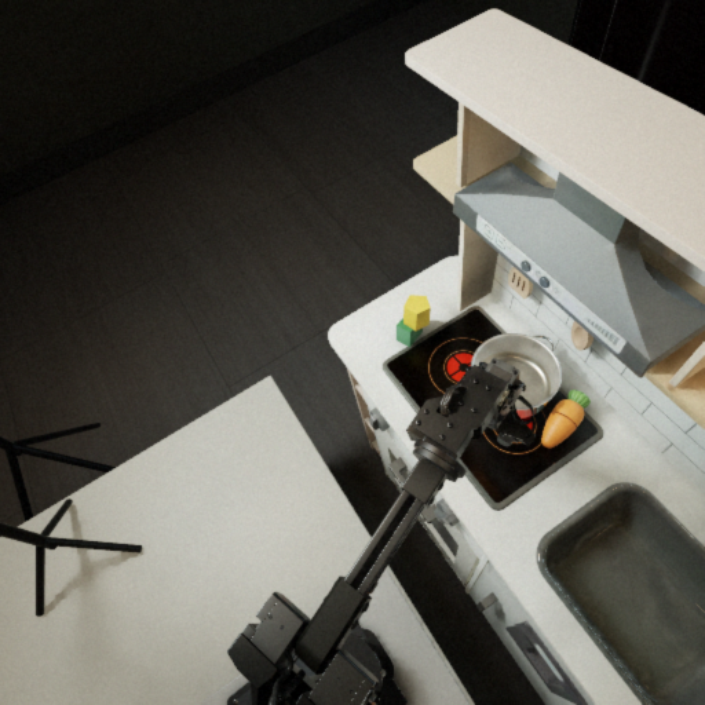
[request] How far back from the lens is the orange carrot at 562,426? A rough figure will do.
[reply] 66 cm
[request] Looking at this photo, is the surface at 434,143 farther from the camera than the yellow block at 415,318?
[reply] yes
[request] Is the gap between the camera and the surface at 702,229 smaller than 20 cm?
[reply] no
[request] How far from the camera would you say the surface at 256,175 is? A rough figure will do.
[reply] 194 cm
[request] Determine whether the surface at 696,621 is located at a distance greater than 37 cm from the camera.
[reply] yes
